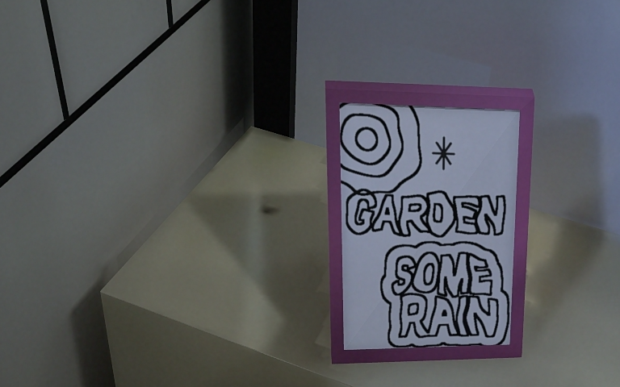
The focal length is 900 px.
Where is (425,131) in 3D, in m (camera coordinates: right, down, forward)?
(0.074, -0.040, 0.576)

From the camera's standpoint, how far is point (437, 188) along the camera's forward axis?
586 mm

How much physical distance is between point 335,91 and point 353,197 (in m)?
0.071

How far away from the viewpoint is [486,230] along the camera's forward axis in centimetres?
59.6

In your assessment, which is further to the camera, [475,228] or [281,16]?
[281,16]

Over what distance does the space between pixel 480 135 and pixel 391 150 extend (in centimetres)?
5.8

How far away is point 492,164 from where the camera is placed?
58.2 cm

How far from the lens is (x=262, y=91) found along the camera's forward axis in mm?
800

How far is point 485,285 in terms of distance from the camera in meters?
0.608

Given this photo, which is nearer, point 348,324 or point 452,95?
point 452,95

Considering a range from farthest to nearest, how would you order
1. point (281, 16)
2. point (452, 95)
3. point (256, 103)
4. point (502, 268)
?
point (256, 103), point (281, 16), point (502, 268), point (452, 95)

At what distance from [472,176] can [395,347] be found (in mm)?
131

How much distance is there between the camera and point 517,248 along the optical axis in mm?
600

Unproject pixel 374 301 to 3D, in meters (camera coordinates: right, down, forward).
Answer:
(0.044, 0.073, 0.608)

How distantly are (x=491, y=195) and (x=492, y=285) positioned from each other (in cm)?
6.4

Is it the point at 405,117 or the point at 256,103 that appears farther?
the point at 256,103

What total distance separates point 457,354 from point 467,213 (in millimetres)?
103

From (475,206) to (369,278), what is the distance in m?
0.085

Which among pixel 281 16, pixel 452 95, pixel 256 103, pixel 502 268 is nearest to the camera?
pixel 452 95

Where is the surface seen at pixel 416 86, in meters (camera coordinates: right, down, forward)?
(0.067, -0.068, 0.571)

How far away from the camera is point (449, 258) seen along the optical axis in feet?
1.971

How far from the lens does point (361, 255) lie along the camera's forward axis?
59.9 centimetres

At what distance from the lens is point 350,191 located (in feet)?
1.928
